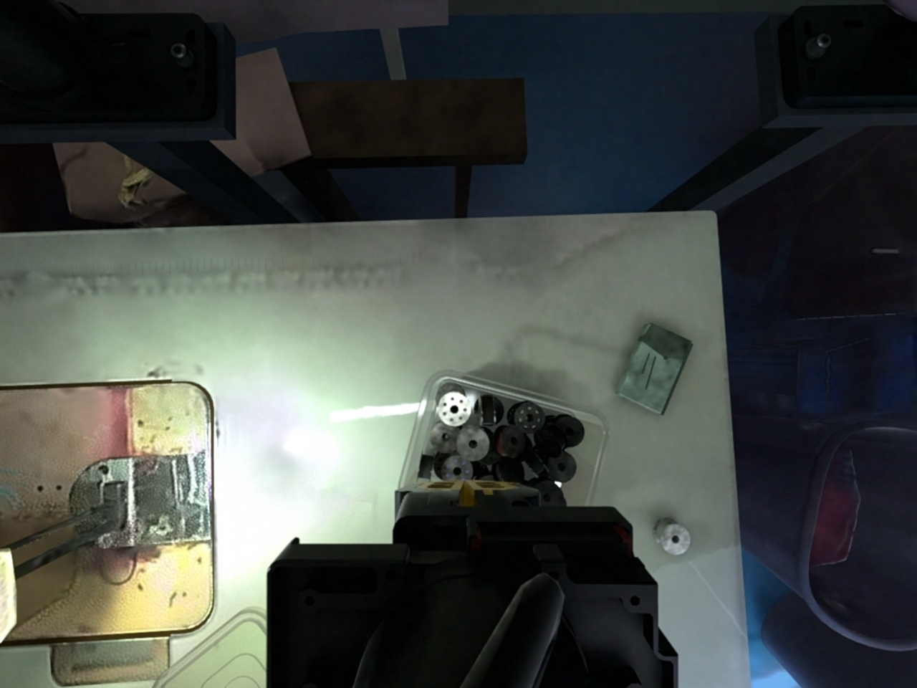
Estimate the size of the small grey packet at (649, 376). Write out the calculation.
True size ≈ 5.9 cm
Edge pixels: (638, 404), (670, 331)
Size in the image = √((670 - 638)² + (404 - 331)²) = 80 px
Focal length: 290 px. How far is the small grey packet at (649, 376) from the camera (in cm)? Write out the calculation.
Distance from the camera = focal length × true size / size in the image = 290 × 5.9 / 80 = 21.4 cm
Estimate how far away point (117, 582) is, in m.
0.205
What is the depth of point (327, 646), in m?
0.076
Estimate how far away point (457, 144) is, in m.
0.496
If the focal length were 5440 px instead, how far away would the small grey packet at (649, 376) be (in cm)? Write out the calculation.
Distance from the camera = focal length × true size / size in the image = 5440 × 5.9 / 80 = 401.2 cm
